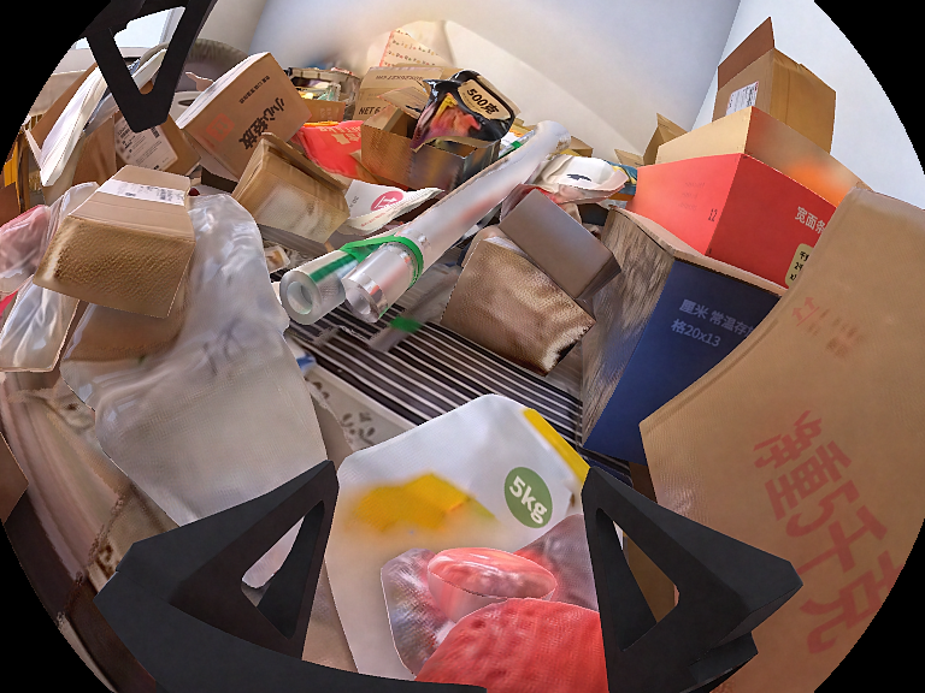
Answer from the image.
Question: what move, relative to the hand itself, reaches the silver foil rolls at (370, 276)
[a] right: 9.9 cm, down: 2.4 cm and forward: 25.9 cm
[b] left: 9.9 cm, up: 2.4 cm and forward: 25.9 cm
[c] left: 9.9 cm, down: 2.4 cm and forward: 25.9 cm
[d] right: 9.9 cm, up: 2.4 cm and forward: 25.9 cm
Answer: b

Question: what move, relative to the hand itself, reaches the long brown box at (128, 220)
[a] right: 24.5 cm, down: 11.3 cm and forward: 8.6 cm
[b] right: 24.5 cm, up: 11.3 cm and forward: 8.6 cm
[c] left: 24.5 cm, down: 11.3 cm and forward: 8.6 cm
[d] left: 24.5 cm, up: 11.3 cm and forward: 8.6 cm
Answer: d

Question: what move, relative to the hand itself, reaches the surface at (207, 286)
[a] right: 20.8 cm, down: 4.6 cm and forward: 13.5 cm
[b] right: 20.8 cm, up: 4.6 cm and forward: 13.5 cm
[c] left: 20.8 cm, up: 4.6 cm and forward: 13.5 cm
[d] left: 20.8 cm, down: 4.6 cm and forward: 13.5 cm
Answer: c

